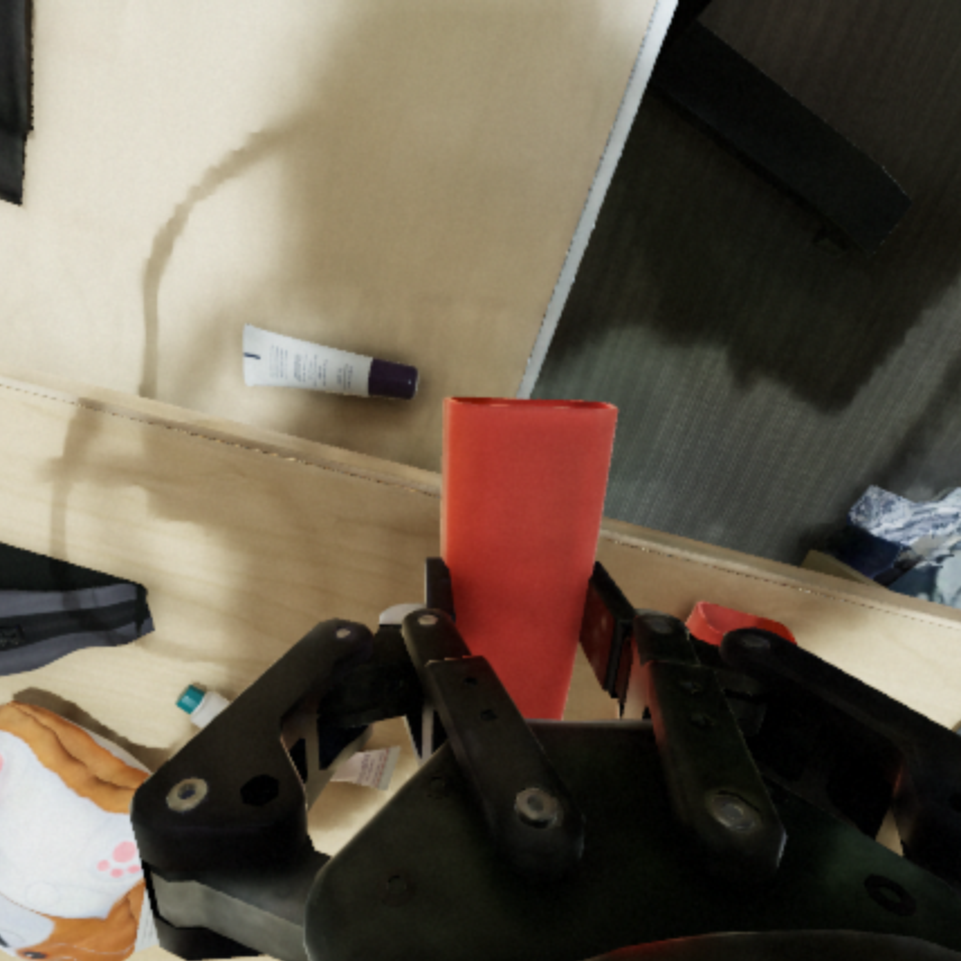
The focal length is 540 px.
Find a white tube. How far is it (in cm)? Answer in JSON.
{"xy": [308, 371], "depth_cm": 24.9}
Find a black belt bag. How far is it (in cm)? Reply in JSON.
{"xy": [10, 629], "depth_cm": 22.0}
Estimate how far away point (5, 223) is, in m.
0.24
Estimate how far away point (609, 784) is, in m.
0.08
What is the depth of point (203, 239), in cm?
24.3
